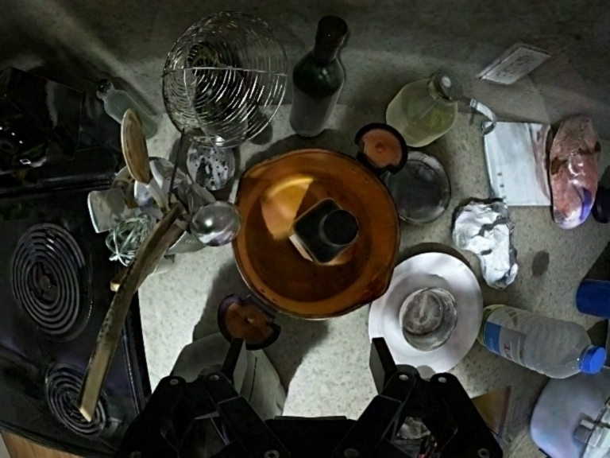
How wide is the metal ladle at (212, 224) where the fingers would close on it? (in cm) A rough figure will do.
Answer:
about 6cm
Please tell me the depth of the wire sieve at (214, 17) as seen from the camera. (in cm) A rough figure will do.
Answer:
about 23cm
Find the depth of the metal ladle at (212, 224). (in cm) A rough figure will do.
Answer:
about 32cm
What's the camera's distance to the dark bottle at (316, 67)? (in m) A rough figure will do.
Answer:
about 0.33m
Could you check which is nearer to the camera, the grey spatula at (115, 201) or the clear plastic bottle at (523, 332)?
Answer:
the grey spatula
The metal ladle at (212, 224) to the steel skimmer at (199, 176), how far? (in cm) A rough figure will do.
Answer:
about 6cm
